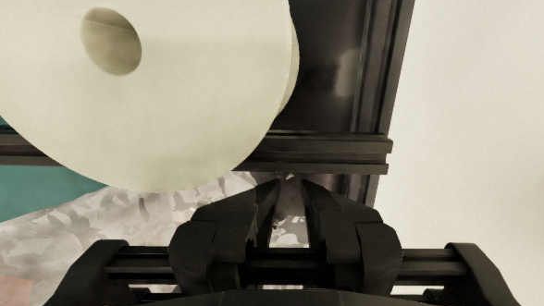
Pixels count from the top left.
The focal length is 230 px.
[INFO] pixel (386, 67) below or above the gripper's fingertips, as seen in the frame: above
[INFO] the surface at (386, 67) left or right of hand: right
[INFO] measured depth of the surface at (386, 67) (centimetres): 13.2
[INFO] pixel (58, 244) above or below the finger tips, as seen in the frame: below
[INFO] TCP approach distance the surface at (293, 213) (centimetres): 1.0
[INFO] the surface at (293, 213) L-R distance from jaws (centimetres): right by 0.2
